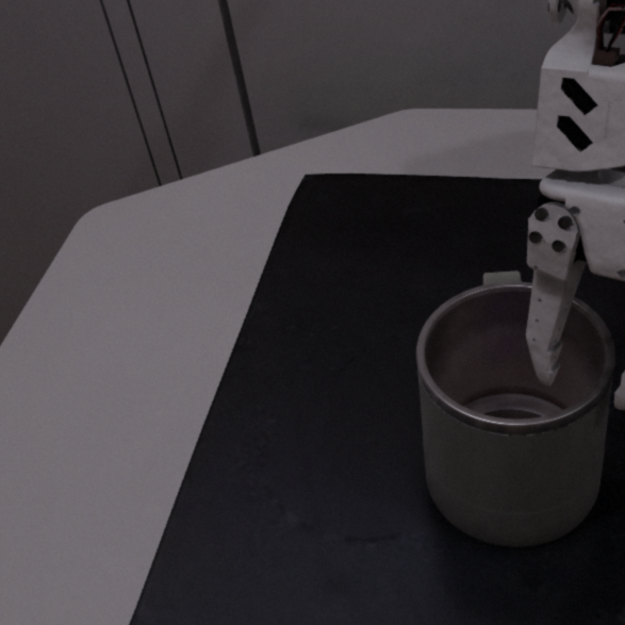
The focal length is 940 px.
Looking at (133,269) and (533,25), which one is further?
(533,25)

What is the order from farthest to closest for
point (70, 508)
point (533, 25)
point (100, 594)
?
point (533, 25) → point (70, 508) → point (100, 594)

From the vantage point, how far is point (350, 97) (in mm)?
853

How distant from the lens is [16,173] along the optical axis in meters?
1.025

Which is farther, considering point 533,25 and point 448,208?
point 533,25

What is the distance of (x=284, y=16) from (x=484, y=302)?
44.7 centimetres

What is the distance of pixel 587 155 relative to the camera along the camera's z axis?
0.345 meters

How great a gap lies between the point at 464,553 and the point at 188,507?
0.149 metres

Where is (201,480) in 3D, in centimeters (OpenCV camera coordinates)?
(-6.1, 9.3, 51.6)

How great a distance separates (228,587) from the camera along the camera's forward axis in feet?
1.533

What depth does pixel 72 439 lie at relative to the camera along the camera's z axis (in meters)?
0.551

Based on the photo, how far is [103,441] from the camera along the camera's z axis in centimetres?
54.6

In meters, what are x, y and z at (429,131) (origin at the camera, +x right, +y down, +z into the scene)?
(0.090, -0.139, 0.718)

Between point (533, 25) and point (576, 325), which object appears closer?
point (576, 325)

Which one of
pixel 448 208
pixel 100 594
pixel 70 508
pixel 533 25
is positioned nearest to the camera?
pixel 100 594

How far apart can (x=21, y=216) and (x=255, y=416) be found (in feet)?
2.076

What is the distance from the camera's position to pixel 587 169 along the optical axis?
347 millimetres

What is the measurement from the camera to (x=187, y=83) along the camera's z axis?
885 millimetres

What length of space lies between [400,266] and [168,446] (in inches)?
7.61

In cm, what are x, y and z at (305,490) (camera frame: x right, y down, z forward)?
(-0.4, 9.6, 50.2)

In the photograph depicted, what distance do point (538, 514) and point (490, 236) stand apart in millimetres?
237

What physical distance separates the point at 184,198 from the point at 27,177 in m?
0.394

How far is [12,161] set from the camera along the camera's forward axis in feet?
3.327
